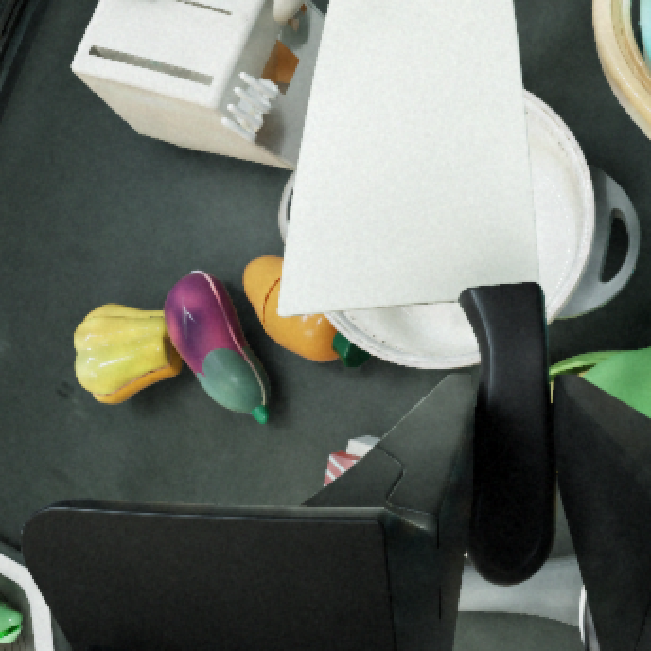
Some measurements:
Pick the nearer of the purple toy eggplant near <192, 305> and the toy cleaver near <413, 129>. The toy cleaver
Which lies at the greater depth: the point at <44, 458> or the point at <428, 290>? The point at <44, 458>
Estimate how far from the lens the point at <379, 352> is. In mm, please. 232 millimetres
